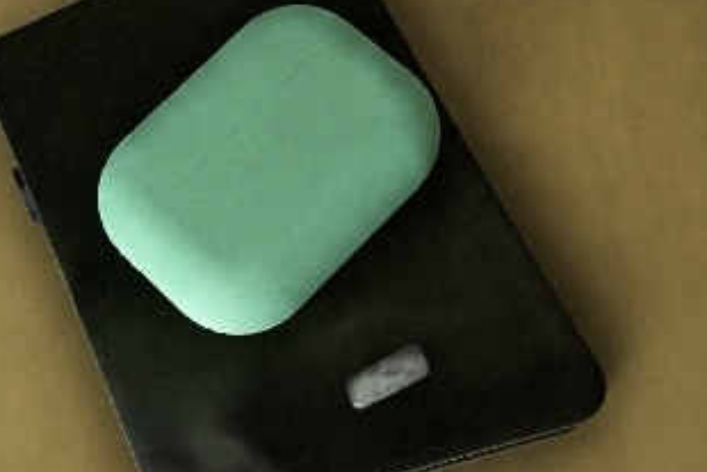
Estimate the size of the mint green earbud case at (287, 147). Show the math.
Physical span: about 5.8 cm
Edges: (152, 282), (383, 52)
Span in pixels = sqrt((383 - 152)^2 + (282 - 52)^2) = 326 px
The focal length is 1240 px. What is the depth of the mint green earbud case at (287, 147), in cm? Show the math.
Distance from the camera = focal length * physical span / span in pixels = 1240 * 5.8 / 326 = 22.1 cm
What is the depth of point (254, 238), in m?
0.210
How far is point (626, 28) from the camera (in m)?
0.259
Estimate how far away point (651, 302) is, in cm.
23.6
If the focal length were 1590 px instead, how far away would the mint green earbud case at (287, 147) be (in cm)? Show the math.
Distance from the camera = focal length * physical span / span in pixels = 1590 * 5.8 / 326 = 28.3 cm
